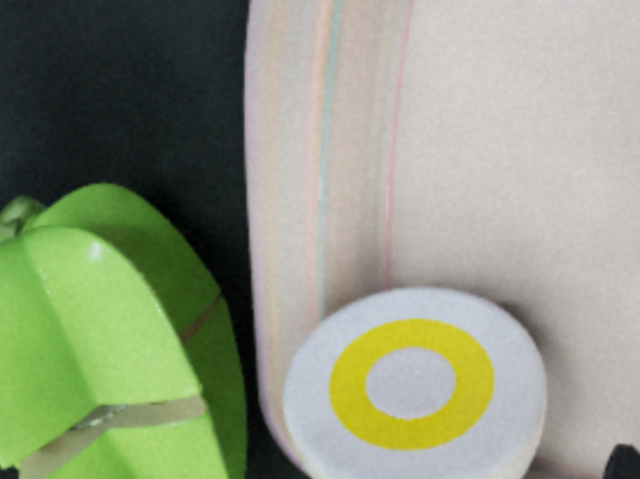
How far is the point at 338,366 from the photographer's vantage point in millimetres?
164

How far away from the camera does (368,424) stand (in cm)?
15.5

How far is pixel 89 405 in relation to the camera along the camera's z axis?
169 millimetres

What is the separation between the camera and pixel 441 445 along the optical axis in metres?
0.151

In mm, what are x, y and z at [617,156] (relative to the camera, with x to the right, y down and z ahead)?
(43, -12, 156)

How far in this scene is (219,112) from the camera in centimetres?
18.0

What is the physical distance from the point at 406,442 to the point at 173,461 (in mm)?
42

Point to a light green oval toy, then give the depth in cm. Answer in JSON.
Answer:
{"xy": [105, 252], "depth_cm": 15.9}

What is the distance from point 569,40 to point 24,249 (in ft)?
0.281

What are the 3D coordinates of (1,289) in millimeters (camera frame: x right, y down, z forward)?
(-47, 7, 160)

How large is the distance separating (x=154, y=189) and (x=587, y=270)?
0.076m

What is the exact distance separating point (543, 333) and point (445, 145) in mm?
34

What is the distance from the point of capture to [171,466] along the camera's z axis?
0.174 metres

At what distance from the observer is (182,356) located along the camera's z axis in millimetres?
162

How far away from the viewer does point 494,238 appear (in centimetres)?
16.8
